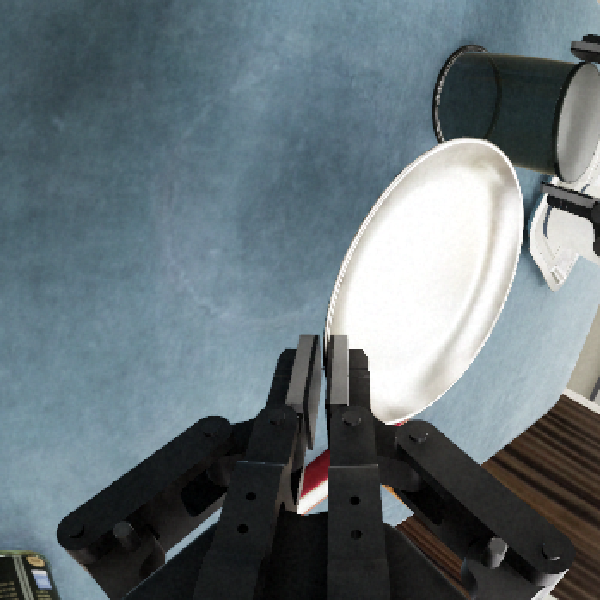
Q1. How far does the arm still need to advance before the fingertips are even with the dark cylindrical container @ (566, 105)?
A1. 138 mm

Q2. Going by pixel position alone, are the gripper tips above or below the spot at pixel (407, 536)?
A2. above

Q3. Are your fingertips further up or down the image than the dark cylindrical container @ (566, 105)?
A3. down

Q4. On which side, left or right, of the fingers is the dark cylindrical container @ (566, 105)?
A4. right

